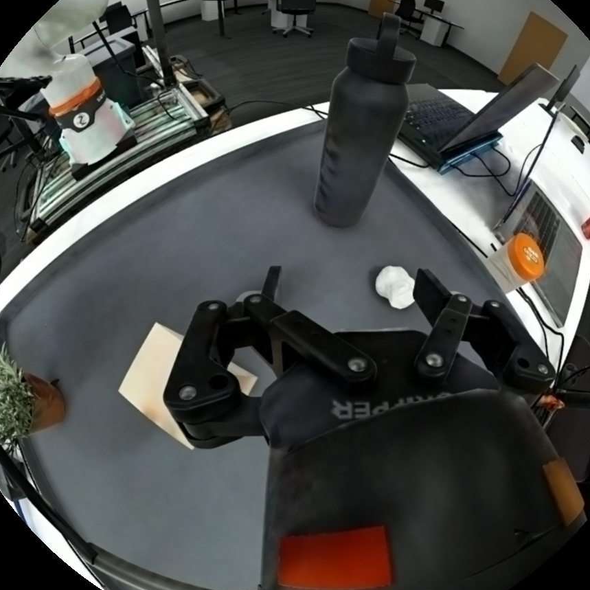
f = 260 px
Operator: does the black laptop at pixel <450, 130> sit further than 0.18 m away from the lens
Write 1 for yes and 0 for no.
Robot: 1
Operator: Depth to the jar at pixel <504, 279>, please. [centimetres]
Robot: About 29.2 cm.
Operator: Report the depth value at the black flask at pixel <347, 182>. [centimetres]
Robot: About 25.8 cm.
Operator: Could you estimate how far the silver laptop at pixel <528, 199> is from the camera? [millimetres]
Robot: About 397 mm.
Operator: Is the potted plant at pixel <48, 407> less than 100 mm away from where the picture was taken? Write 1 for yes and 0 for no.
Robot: 0
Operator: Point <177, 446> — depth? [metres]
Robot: About 0.248 m.
